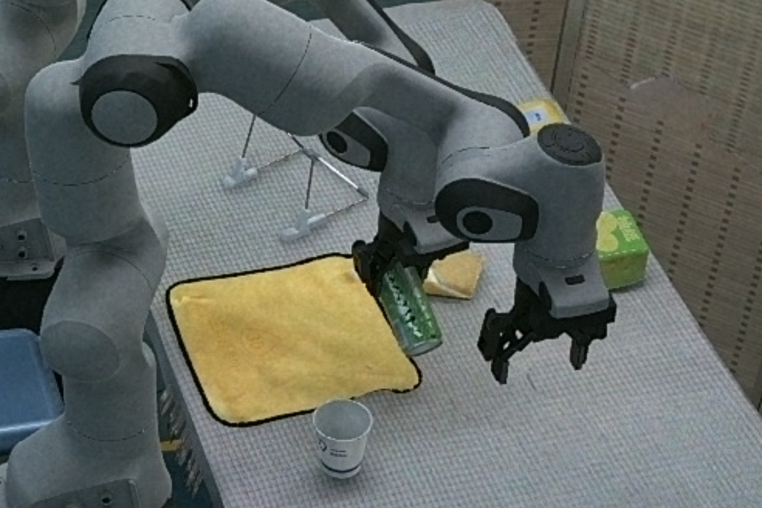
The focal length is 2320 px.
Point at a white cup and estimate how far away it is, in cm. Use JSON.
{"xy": [344, 437], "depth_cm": 292.6}
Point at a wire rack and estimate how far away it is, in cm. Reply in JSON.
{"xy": [305, 226], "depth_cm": 323.4}
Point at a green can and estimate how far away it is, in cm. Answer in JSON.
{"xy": [403, 313], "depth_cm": 296.2}
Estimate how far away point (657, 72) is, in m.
3.582
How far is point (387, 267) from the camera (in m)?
2.937
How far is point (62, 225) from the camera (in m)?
2.518
